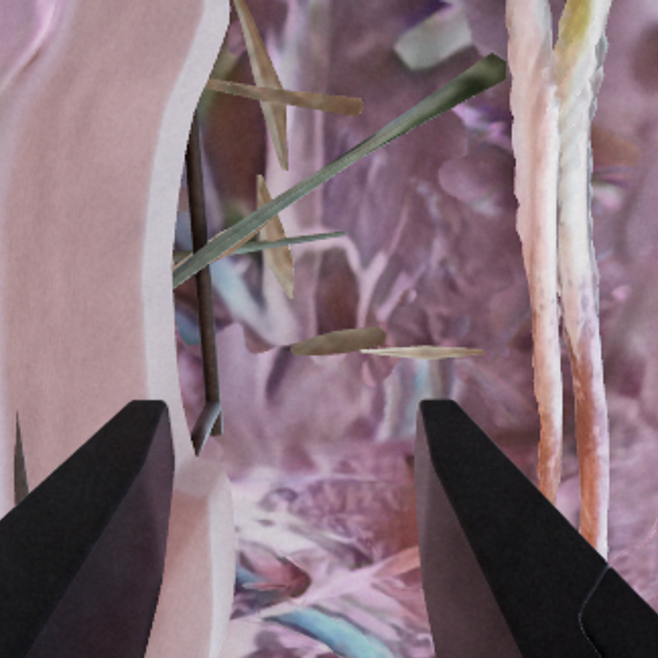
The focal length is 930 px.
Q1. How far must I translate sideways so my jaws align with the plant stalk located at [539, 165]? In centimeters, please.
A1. Roughly 9.6 cm right for the plant stalk located at [539, 165].

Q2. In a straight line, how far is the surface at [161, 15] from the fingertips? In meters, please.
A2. Approximately 0.167 m.

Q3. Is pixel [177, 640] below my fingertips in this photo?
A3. Yes.

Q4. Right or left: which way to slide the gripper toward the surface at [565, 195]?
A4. Hmm, right.

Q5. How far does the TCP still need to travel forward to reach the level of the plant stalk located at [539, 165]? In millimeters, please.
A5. Approximately 297 mm.

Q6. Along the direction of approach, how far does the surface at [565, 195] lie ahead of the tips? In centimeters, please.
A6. 30.2 cm in the pointing direction.

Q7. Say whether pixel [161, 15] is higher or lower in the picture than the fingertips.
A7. In the picture, pixel [161, 15] appears higher than the fingertips.

